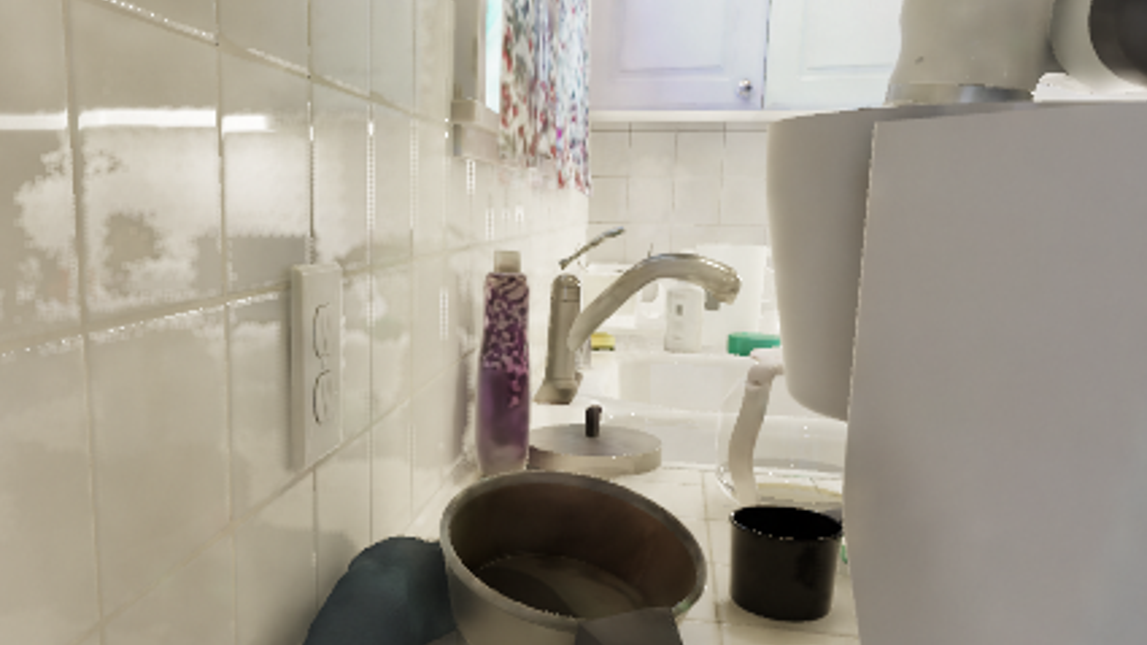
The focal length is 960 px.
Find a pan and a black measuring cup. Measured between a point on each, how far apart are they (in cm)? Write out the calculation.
Pan: pixel (541, 549), depth ≈ 67.9 cm
Black measuring cup: pixel (770, 541), depth ≈ 64.4 cm
Difference across the image ≈ 15.1 cm
Depth difference = 67.9 - 64.4 = 3.5 cm
Distance = √(difference across the image² + depth difference²) = √(15.1² + 3.5²) = 15.5 cm
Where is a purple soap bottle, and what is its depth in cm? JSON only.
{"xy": [508, 349], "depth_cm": 97.3}
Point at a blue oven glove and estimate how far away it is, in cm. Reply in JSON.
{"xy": [362, 608], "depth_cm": 53.4}
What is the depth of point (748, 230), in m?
2.340
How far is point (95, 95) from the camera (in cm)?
33.6
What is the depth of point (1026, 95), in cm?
60.4
